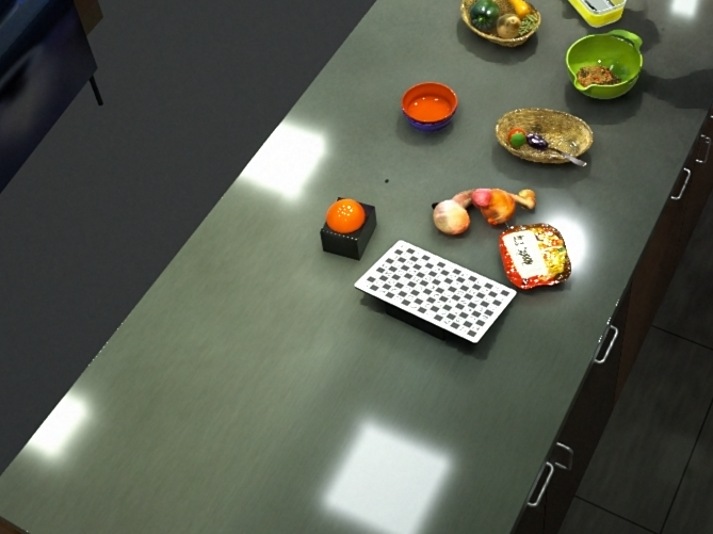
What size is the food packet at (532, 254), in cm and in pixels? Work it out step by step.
Actual span ≈ 14.8 cm
Endpoints: (503, 260), (567, 248)
Apparent span = √((567 − 503)² + (260 − 248)²) = 65 px
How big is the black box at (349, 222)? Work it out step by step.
Actual span ≈ 13.5 cm
Endpoints: (340, 255), (356, 201)
Apparent span = √((356 − 340)² + (255 − 201)²) = 56 px
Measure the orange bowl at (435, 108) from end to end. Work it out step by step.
Actual span ≈ 13.9 cm
Endpoints: (401, 103), (456, 103)
Apparent span = 456 − 401 = 55 px
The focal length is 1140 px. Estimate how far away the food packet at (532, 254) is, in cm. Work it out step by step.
Distance from the camera = focal length × actual span / apparent span = 1140 × 14.8 / 65 = 259.6 cm
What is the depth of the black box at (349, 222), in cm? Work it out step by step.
Distance from the camera = focal length × actual span / apparent span = 1140 × 13.5 / 56 = 274.8 cm
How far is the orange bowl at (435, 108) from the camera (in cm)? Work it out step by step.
Distance from the camera = focal length × actual span / apparent span = 1140 × 13.9 / 55 = 288.1 cm
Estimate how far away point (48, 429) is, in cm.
239.2
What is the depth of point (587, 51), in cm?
294.5
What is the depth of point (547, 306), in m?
2.490
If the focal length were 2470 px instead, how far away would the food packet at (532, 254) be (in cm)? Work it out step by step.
Distance from the camera = focal length × actual span / apparent span = 2470 × 14.8 / 65 = 562.4 cm
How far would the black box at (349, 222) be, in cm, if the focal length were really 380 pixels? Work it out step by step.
Distance from the camera = focal length × actual span / apparent span = 380 × 13.5 / 56 = 91.6 cm
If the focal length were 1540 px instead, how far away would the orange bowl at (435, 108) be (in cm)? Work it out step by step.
Distance from the camera = focal length × actual span / apparent span = 1540 × 13.9 / 55 = 389.2 cm
